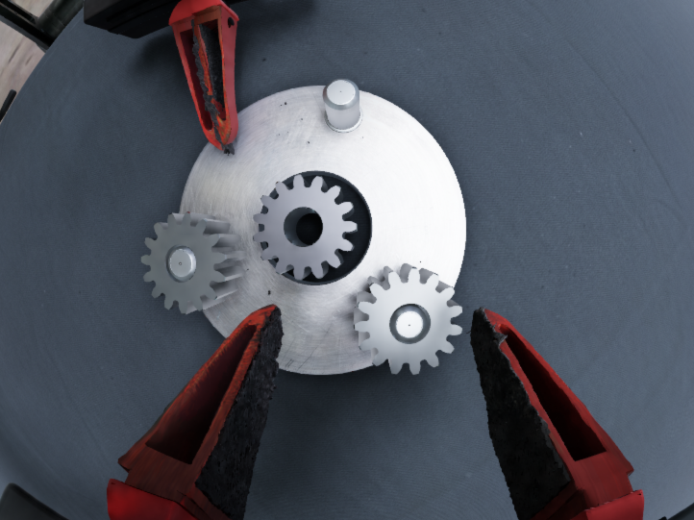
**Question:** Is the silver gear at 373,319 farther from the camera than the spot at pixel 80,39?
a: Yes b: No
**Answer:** b: No

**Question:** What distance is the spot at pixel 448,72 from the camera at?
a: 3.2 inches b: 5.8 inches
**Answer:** b: 5.8 inches

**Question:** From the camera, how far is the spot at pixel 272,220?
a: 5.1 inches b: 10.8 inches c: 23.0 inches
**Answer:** a: 5.1 inches

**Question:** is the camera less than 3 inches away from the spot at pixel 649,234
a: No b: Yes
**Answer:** a: No

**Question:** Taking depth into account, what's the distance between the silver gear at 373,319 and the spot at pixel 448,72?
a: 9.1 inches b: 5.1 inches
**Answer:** b: 5.1 inches

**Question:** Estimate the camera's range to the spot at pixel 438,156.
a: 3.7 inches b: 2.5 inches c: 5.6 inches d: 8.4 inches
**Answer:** c: 5.6 inches

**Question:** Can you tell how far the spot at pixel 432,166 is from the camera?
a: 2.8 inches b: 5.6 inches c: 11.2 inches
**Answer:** b: 5.6 inches

